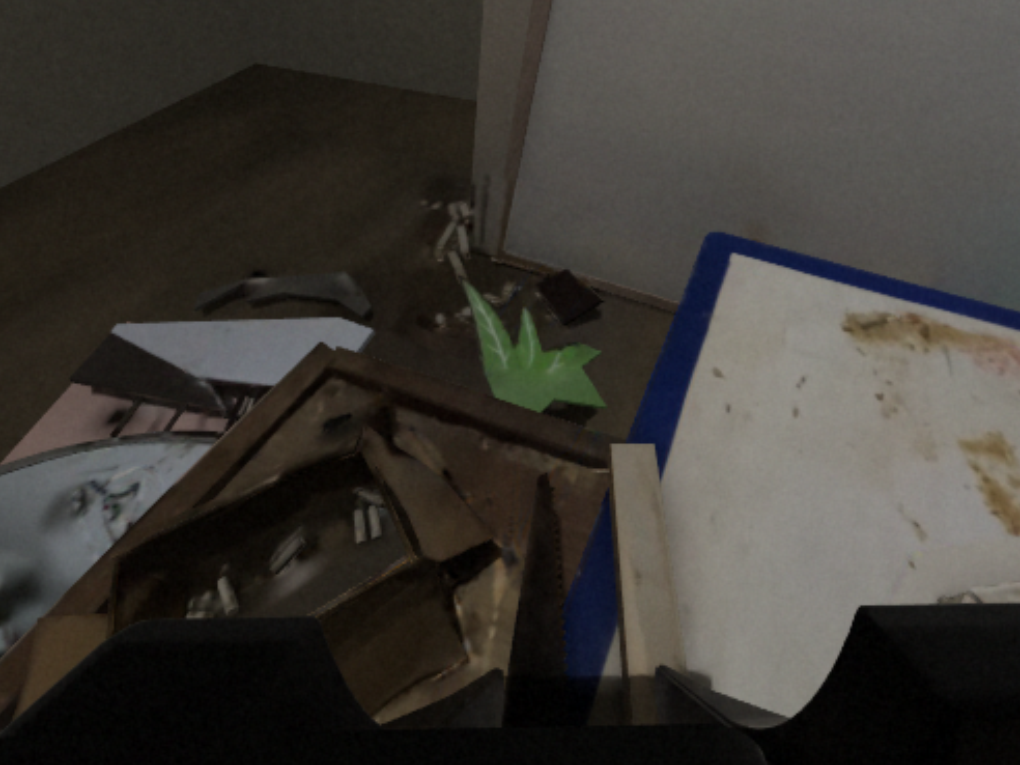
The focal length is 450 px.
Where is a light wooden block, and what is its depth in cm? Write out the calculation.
Pixel: (635, 571)
Endpoints: (616, 586), (673, 579)
Size in pixels = √((673 − 616)² + (586 − 579)²) = 57 px
True size ≈ 2.9 cm
Depth = focal length × true size ÷ size in pixels = 450 × 2.9 ÷ 57 = 22.9 cm
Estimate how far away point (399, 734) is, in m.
0.032
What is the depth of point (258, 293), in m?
1.241
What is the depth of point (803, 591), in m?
0.241
